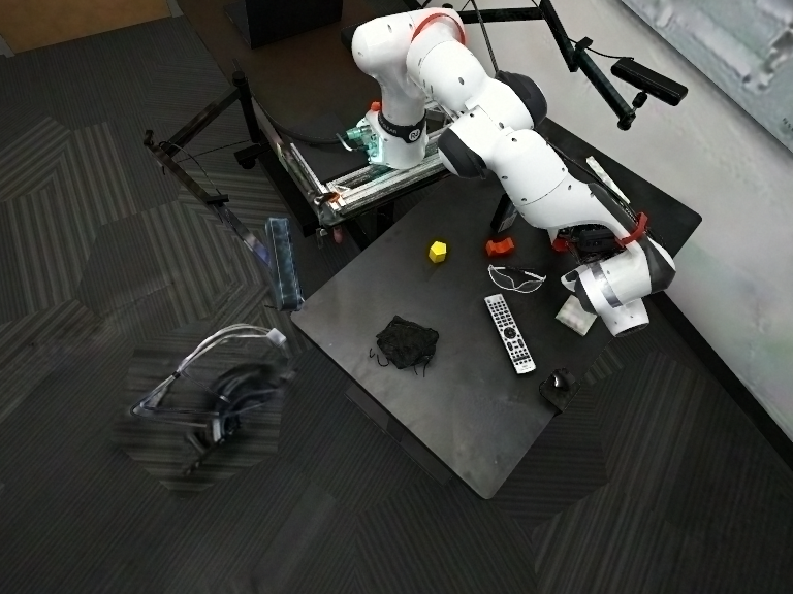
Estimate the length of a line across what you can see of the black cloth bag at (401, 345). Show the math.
Physical span ~ 13.7 cm
Edges: (375, 335), (432, 357)
Span in the image = sqrt((432 - 375)**2 + (357 - 335)**2) = 61 px
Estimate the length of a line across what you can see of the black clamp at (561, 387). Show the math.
Physical span ~ 7.6 cm
Edges: (548, 401), (573, 376)
Span in the image = sqrt((573 - 548)**2 + (401 - 376)**2) = 35 px
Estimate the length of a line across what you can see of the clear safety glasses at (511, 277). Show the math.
Physical span ~ 12.5 cm
Edges: (490, 275), (541, 282)
Span in the image = sqrt((541 - 490)**2 + (282 - 275)**2) = 51 px
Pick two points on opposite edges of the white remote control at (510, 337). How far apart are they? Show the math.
Physical span ~ 20.7 cm
Edges: (491, 295), (527, 374)
Span in the image = sqrt((527 - 491)**2 + (374 - 295)**2) = 87 px
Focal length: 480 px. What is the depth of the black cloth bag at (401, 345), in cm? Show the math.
Depth = focal length * physical span / span in the image = 480 * 13.7 / 61 = 107.8 cm
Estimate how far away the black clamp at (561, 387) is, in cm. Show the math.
Depth = focal length * physical span / span in the image = 480 * 7.6 / 35 = 104.2 cm
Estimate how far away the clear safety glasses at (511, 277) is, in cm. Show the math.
Depth = focal length * physical span / span in the image = 480 * 12.5 / 51 = 117.6 cm
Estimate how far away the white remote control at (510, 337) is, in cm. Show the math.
Depth = focal length * physical span / span in the image = 480 * 20.7 / 87 = 114.2 cm
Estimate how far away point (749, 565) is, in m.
1.71
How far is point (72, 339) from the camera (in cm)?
197.0
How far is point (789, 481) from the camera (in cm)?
184.6
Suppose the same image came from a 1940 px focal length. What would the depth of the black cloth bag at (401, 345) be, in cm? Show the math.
Depth = focal length * physical span / span in the image = 1940 * 13.7 / 61 = 435.7 cm
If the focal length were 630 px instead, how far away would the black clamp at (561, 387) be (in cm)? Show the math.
Depth = focal length * physical span / span in the image = 630 * 7.6 / 35 = 136.8 cm
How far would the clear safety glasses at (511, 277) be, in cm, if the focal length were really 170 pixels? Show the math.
Depth = focal length * physical span / span in the image = 170 * 12.5 / 51 = 41.7 cm
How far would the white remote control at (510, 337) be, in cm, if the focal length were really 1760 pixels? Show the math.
Depth = focal length * physical span / span in the image = 1760 * 20.7 / 87 = 418.8 cm
